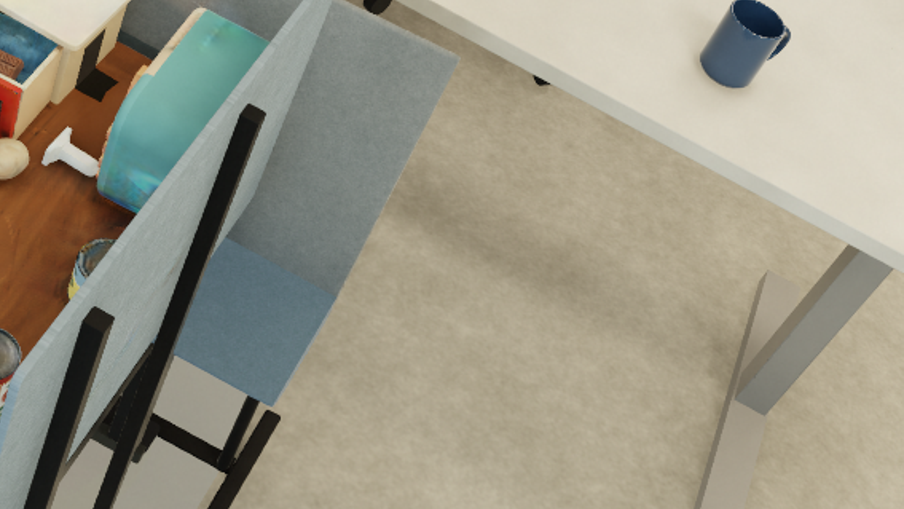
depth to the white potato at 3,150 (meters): 1.63
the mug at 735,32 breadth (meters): 0.08
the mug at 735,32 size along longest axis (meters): 0.12
